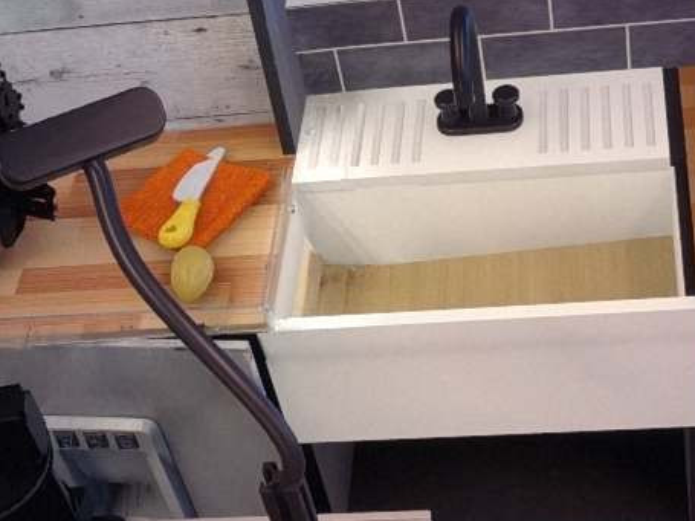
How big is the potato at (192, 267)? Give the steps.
Physical size ~ 4.3 cm
Opposite edges: (183, 297), (199, 247)
Size in the image = sqrt((199 - 183)**2 + (297 - 247)**2) = 52 px
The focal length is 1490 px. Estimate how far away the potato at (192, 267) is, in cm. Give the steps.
Distance = focal length * physical size / size in the image = 1490 * 4.3 / 52 = 123.2 cm
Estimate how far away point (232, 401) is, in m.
1.201
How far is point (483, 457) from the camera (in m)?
1.447
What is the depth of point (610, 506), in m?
1.386
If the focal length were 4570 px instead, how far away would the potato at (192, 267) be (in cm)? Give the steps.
Distance = focal length * physical size / size in the image = 4570 * 4.3 / 52 = 377.9 cm
